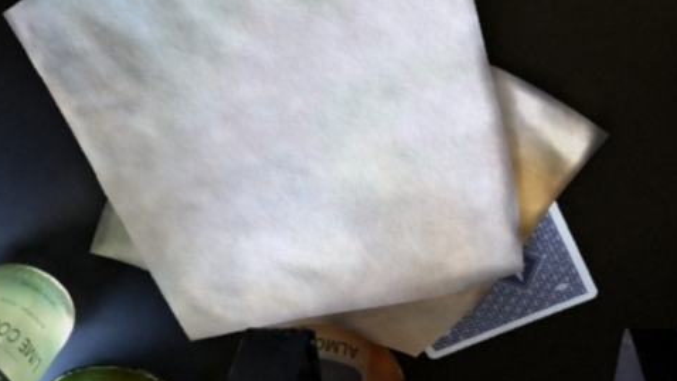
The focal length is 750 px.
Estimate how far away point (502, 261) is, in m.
0.334
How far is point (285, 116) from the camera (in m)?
0.296
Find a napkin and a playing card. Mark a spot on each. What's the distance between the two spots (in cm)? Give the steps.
Napkin: at (564, 142), depth ≈ 30.5 cm
Playing card: at (519, 295), depth ≈ 34.8 cm
Difference in the image plane ≈ 6.6 cm
Depth difference = 34.8 − 30.5 = 4.3 cm
Straight-line distance = √(difference in the image plane² + depth difference²) = √(6.6² + 4.3²) = 7.9 cm
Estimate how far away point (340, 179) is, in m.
0.312
